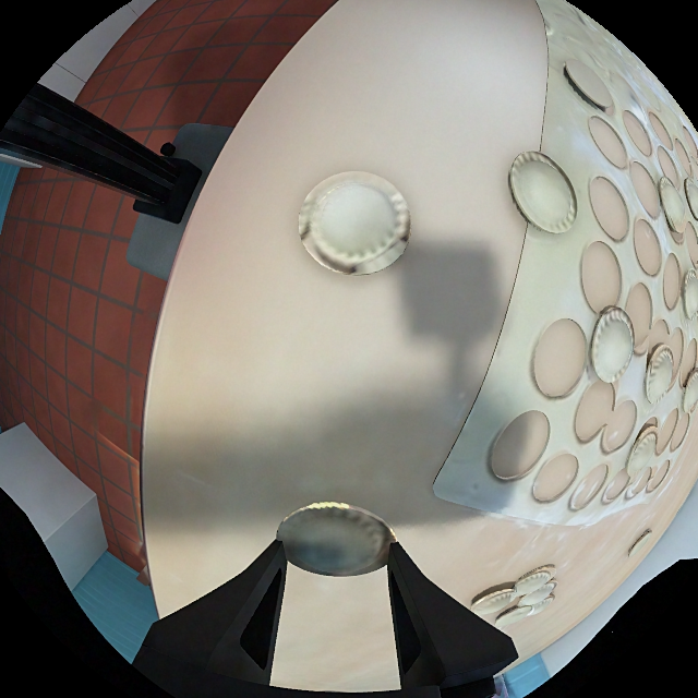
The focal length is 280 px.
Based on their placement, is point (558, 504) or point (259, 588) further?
point (558, 504)

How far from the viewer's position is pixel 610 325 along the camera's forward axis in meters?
0.115

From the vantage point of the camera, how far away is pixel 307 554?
0.093m

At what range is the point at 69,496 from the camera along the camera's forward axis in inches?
34.17

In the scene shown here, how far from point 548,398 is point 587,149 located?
0.530 feet

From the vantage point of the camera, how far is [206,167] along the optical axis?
0.570 meters

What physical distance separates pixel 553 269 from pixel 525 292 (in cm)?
2.3

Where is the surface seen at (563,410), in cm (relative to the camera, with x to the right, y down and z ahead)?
(12.7, 3.6, 13.1)

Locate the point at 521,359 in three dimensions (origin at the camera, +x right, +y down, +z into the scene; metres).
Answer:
(0.088, 0.005, 0.126)

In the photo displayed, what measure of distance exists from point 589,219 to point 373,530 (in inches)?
7.80

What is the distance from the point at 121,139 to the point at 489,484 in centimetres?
67.7

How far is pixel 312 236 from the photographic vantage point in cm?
11.6

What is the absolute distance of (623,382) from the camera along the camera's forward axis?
0.128 meters

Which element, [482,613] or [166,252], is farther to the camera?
[166,252]

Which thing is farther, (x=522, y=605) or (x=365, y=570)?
(x=522, y=605)

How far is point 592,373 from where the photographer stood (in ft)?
0.416

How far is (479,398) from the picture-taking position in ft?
0.431
